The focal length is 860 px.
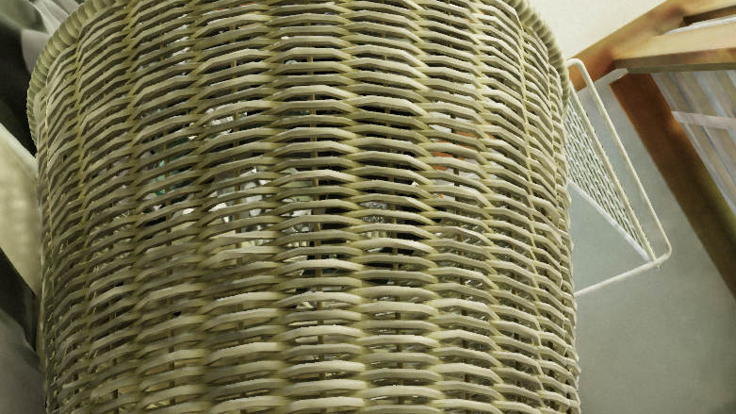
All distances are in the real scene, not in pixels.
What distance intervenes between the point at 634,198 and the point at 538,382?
1953mm

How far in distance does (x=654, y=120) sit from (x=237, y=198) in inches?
72.89

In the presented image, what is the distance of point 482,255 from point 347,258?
54 millimetres

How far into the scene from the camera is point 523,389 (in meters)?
0.311

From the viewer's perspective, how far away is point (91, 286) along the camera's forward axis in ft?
1.050

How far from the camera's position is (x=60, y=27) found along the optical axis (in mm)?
382

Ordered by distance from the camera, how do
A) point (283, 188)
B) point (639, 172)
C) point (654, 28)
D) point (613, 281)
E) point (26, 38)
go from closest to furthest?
point (283, 188)
point (26, 38)
point (613, 281)
point (654, 28)
point (639, 172)

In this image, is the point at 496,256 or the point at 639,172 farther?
the point at 639,172

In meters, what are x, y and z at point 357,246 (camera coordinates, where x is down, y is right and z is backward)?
(0.014, -0.004, -0.303)

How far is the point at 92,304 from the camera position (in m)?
0.319

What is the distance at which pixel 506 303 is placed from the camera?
47.7 cm

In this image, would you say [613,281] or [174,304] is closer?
[174,304]

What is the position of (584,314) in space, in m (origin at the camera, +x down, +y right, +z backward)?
(0.272, 0.551, -2.221)

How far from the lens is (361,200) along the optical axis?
309 millimetres

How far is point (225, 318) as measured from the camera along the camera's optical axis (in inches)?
11.40

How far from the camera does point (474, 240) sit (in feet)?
1.722

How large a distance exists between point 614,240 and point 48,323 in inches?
78.10
